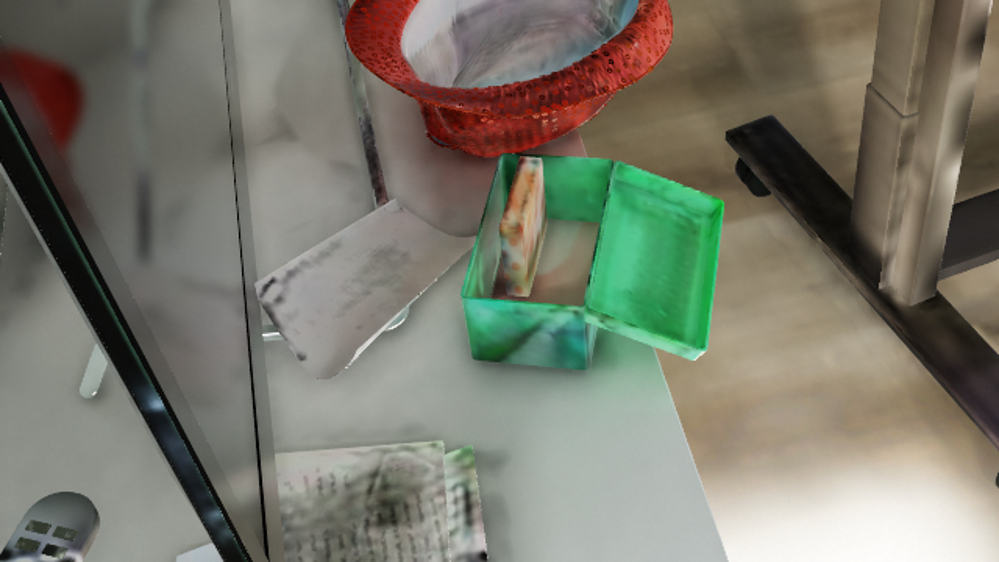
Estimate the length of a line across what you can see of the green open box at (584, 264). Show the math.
Real size ≈ 16.3 cm
Endpoints: (473, 252), (716, 279)
Apparent size = sqrt((716 - 473)^2 + (279 - 252)^2) = 244 px
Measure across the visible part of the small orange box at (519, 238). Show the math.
Real size ≈ 9.4 cm
Endpoints: (507, 290), (540, 157)
Apparent size = sqrt((540 - 507)^2 + (290 - 157)^2) = 137 px
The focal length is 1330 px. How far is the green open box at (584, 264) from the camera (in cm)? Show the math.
Distance from the camera = focal length * real size / apparent size = 1330 * 16.3 / 244 = 88.8 cm
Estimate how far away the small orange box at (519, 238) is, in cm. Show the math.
Distance from the camera = focal length * real size / apparent size = 1330 * 9.4 / 137 = 91.3 cm
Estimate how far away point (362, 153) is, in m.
1.044
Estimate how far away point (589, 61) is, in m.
0.946
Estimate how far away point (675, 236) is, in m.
0.910
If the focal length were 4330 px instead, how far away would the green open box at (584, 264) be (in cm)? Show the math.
Distance from the camera = focal length * real size / apparent size = 4330 * 16.3 / 244 = 289.3 cm
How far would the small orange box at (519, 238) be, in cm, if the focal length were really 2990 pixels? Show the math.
Distance from the camera = focal length * real size / apparent size = 2990 * 9.4 / 137 = 205.2 cm
